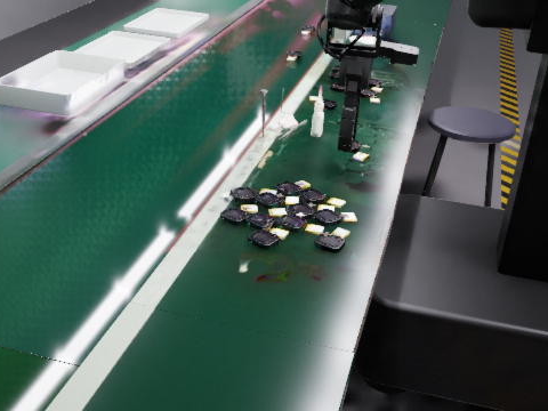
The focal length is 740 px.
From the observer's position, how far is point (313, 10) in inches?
107.43

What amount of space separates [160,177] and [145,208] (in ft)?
0.419

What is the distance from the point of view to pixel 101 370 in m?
0.910

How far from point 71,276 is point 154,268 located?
124 millimetres

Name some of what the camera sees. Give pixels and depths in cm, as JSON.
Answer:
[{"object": "stool", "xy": [500, 129], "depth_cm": 235.4}]

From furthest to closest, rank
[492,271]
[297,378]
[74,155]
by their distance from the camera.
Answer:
[492,271], [74,155], [297,378]

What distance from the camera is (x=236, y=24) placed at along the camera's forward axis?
8.156 feet

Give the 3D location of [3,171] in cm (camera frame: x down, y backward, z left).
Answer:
(-6.3, -138.1, 50.9)

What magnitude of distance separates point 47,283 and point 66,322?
0.103m

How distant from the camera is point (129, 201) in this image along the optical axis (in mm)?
1320

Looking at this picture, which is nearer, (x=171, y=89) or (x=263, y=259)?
(x=263, y=259)

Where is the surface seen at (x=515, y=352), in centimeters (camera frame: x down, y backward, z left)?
(31.6, -160.1, -52.0)

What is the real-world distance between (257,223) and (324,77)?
873mm

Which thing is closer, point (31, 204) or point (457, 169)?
point (31, 204)

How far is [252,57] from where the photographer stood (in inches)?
84.83

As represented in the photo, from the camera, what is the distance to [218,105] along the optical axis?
178.3 centimetres

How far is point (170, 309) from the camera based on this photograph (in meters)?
1.033

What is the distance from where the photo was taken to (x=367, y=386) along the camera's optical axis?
73.66 inches
